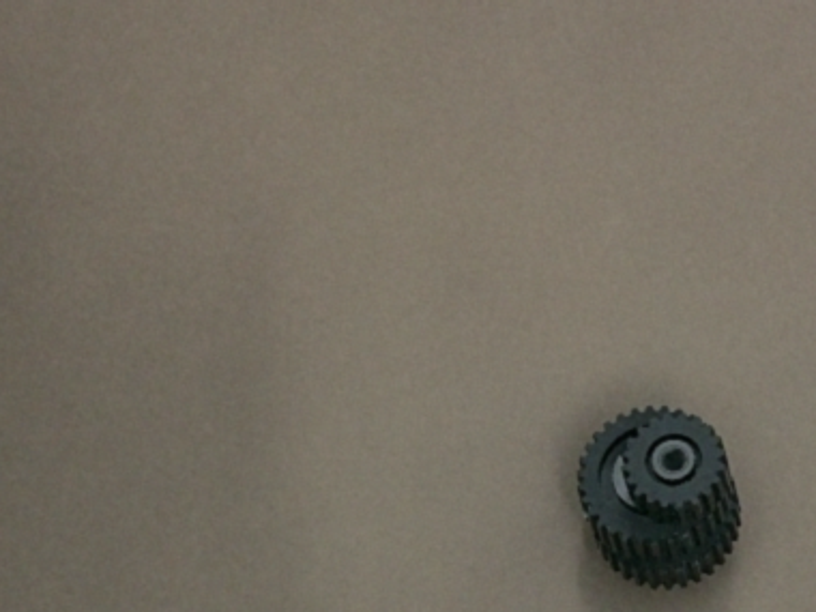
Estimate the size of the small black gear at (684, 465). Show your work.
Actual size ≈ 2.2 cm
Edge pixels: (626, 485), (725, 452)
Size in the image = √((725 - 626)² + (485 - 452)²) = 104 px
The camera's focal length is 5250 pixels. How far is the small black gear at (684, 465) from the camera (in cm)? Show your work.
Depth = focal length × actual size / size in the image = 5250 × 2.2 / 104 = 111.1 cm
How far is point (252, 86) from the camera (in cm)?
119.7
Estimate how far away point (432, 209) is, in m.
1.179
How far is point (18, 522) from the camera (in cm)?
116.6
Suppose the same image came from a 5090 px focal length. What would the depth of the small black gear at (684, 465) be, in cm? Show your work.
Depth = focal length × actual size / size in the image = 5090 × 2.2 / 104 = 107.7 cm
